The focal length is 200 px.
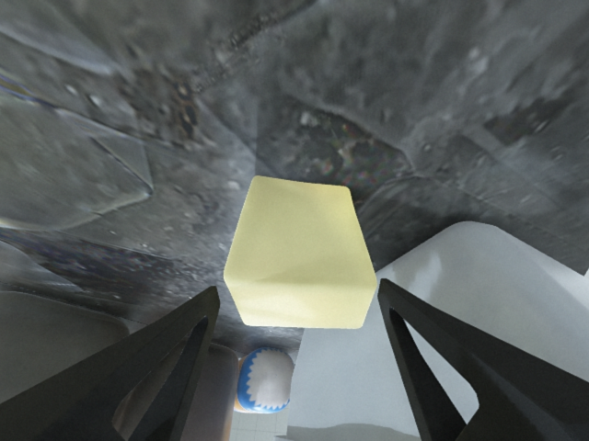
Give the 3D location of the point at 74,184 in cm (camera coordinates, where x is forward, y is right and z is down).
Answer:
(17.1, -17.3, -2.9)

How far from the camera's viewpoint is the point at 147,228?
206 mm

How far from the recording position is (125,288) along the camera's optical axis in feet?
1.015

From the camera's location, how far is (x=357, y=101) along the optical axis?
0.112 metres

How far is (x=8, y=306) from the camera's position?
303 mm

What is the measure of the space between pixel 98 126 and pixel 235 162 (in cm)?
8.3

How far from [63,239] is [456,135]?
1.198 feet

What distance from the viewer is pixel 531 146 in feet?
0.397

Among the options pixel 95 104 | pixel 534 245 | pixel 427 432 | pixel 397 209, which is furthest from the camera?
pixel 534 245

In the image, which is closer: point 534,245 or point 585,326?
point 585,326

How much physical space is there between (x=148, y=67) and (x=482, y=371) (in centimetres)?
17.9

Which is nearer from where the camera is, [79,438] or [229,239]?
[79,438]

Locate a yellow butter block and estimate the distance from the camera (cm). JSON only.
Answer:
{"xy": [271, 259], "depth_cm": 9.8}

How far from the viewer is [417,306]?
0.076 meters

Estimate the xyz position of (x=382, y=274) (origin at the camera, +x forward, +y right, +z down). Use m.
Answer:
(0.216, 0.096, 0.058)

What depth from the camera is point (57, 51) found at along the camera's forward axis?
0.108m

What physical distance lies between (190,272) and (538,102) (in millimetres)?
335

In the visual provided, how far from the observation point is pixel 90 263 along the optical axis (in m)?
0.262
